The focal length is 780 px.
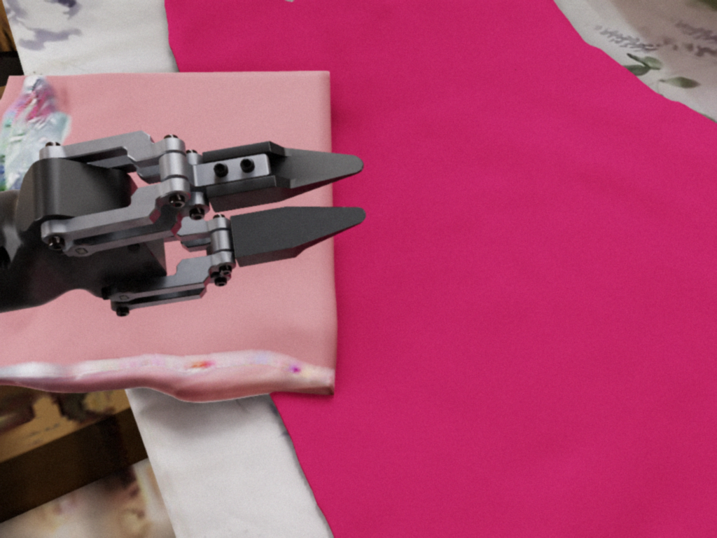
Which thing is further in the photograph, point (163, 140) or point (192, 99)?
point (192, 99)

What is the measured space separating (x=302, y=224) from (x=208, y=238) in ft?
0.155

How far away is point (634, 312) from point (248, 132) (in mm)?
261

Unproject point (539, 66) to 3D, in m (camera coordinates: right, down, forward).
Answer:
(0.128, -0.143, 0.553)

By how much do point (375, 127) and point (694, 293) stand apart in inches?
8.92

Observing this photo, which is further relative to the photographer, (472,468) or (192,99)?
(192,99)

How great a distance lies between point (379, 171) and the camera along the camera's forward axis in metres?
0.505

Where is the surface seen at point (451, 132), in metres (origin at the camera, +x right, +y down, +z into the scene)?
(0.063, -0.091, 0.522)

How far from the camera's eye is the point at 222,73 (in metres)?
0.515

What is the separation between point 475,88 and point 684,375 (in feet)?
0.768

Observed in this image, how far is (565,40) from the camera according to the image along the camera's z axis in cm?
56.6

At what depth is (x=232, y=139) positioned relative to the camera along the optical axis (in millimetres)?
491

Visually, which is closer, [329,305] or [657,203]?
[329,305]

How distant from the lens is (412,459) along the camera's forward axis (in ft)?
1.361

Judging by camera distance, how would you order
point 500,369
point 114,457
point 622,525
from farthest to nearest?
point 114,457 > point 500,369 > point 622,525

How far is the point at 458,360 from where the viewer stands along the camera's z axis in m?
0.443

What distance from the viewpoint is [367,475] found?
0.410 m

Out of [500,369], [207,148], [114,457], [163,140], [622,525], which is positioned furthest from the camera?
[114,457]

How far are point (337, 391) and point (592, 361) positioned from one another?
14.7cm

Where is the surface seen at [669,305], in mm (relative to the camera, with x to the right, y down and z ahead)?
(185, 22, 465)

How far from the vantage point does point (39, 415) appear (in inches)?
36.90

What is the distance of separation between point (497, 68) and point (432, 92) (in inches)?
2.07

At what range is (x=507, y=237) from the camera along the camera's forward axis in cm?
48.4
